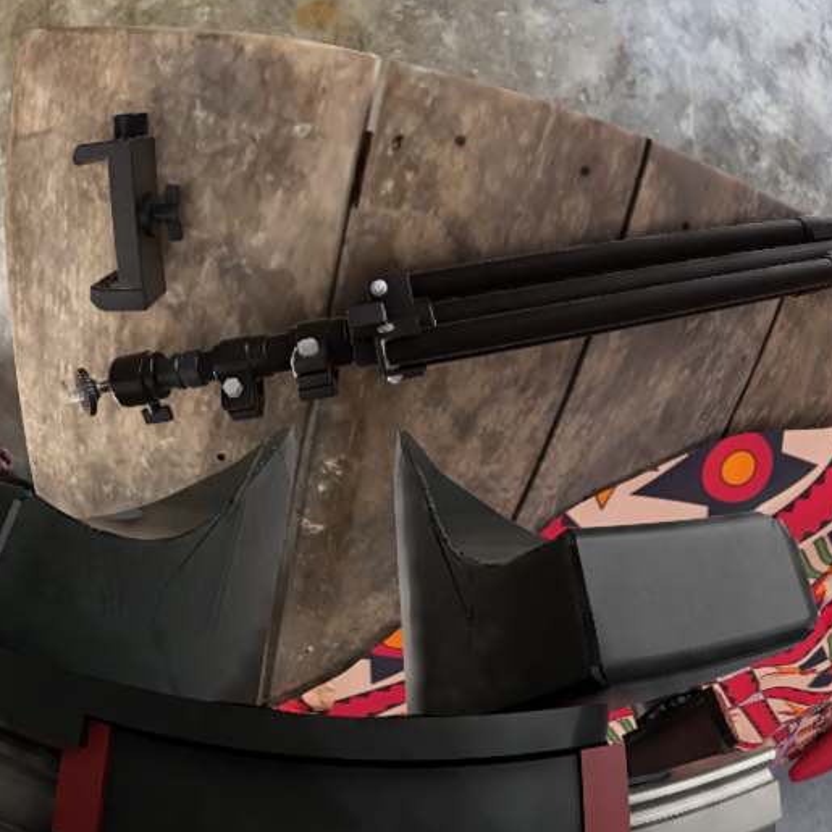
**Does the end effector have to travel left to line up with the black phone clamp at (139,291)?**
Yes.

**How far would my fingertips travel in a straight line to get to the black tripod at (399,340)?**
Around 0.096 m, I'd say.

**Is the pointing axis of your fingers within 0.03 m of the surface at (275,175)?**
No.

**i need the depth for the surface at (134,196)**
It's 0.218 m away.

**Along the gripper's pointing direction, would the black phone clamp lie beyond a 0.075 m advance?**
Yes.

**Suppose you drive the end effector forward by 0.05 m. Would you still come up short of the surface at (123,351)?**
Yes.

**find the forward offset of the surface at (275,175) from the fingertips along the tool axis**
The surface at (275,175) is 0.149 m ahead.

